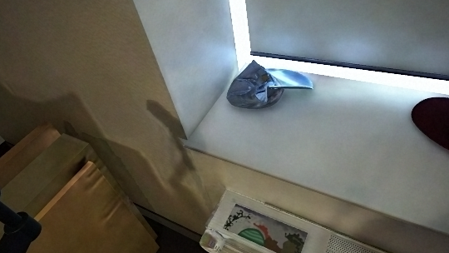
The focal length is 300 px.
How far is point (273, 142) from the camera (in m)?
0.739
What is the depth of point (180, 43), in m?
0.678
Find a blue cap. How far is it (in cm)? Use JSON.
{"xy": [271, 88], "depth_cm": 78.7}
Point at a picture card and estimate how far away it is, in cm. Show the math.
Pixel: (259, 231)
Opposite edges: (229, 215), (302, 247)
Apparent size = sqrt((302 - 229)**2 + (247 - 215)**2) = 80 px
True size ~ 19.8 cm
Depth = focal length * true size / apparent size = 300 * 19.8 / 80 = 74.2 cm
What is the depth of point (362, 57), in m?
0.809
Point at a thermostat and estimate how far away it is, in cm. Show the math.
Pixel: (214, 242)
Opposite edges: (202, 236), (222, 246)
Apparent size = sqrt((222 - 202)**2 + (246 - 236)**2) = 22 px
True size ~ 5.9 cm
Depth = focal length * true size / apparent size = 300 * 5.9 / 22 = 80.5 cm
